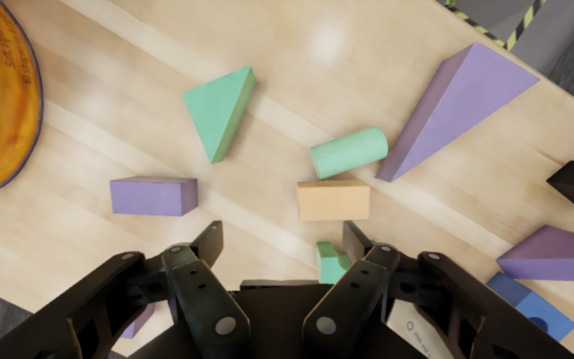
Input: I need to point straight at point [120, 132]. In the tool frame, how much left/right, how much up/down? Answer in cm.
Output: 19.8 cm left / 7.8 cm up
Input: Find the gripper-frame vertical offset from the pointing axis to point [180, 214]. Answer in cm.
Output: 1.1 cm down
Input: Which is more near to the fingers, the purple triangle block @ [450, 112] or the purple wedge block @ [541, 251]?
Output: The purple triangle block
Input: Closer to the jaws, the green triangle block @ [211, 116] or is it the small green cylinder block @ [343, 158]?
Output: The small green cylinder block
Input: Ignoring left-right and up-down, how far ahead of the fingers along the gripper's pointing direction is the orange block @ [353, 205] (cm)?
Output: 5.7 cm
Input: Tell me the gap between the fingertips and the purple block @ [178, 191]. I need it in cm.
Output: 12.8 cm
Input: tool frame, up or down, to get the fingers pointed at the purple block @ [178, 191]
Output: Up
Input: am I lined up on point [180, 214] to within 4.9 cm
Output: No
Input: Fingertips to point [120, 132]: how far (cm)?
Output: 23.4 cm
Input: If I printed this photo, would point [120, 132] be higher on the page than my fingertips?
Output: Yes
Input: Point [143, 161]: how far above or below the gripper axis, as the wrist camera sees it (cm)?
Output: 4.3 cm up
